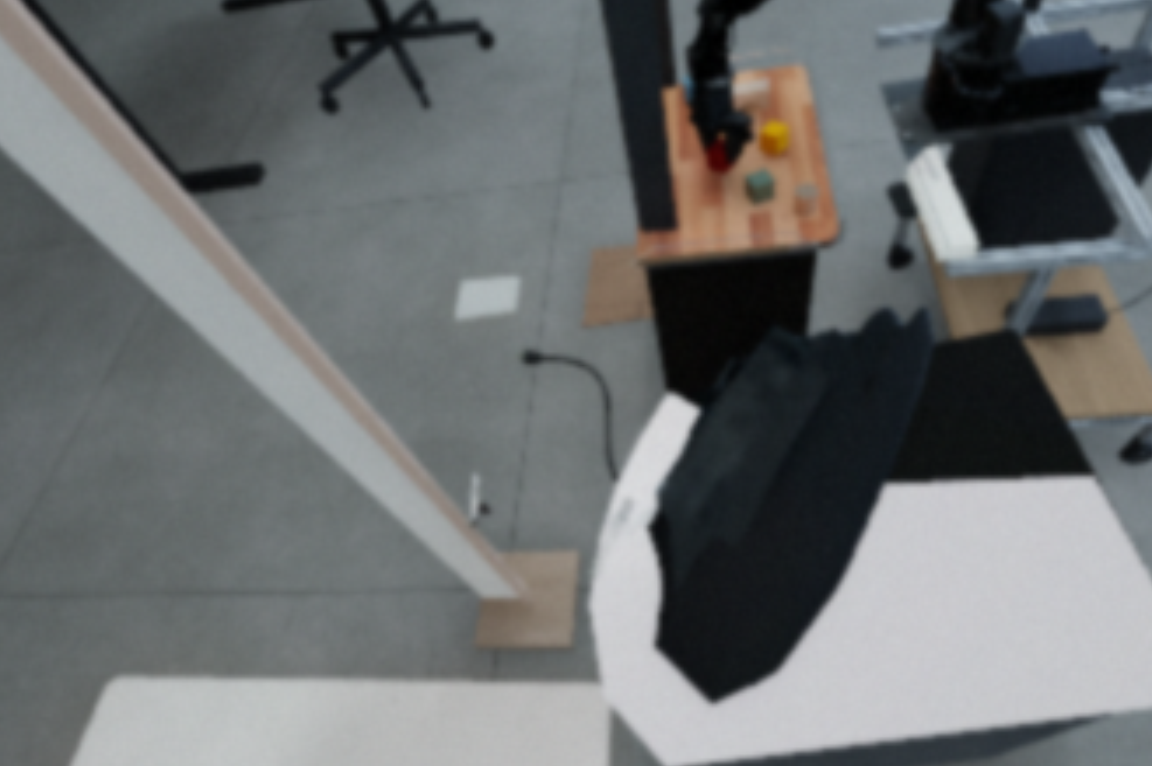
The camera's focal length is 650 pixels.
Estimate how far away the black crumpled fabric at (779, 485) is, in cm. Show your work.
True size ≈ 20.2 cm
Opposite edges: (686, 439), (864, 527)
Apparent size = √((864 − 686)² + (527 − 439)²) = 199 px
Depth = focal length × true size / apparent size = 650 × 20.2 / 199 = 66.0 cm
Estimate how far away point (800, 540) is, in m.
0.635
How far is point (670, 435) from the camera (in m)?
0.756
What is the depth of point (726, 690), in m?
0.593
